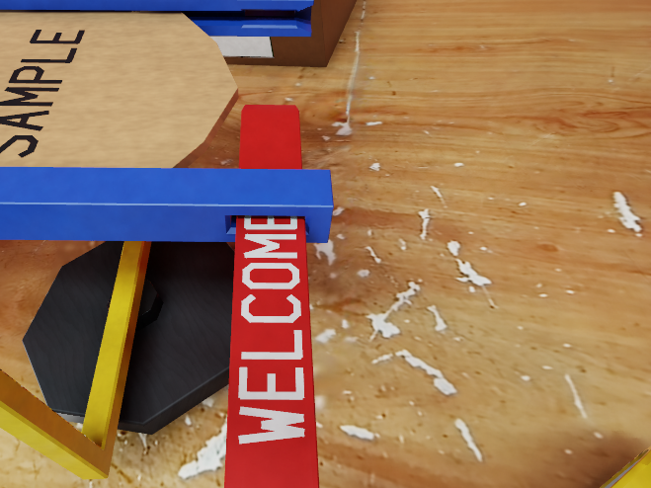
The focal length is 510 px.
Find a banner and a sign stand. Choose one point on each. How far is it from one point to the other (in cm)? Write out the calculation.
Banner: pixel (269, 366), depth ~ 11.0 cm
Sign stand: pixel (95, 357), depth ~ 26.2 cm
Difference across the image ~ 8.8 cm
Depth difference = 26.2 - 11.0 = 15.2 cm
Straight-line distance = sqrt(difference across the image**2 + depth difference**2) = sqrt(8.8**2 + 15.2**2) = 17.6 cm
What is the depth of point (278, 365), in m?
0.110
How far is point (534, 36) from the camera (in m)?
0.370
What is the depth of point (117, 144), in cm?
15.0
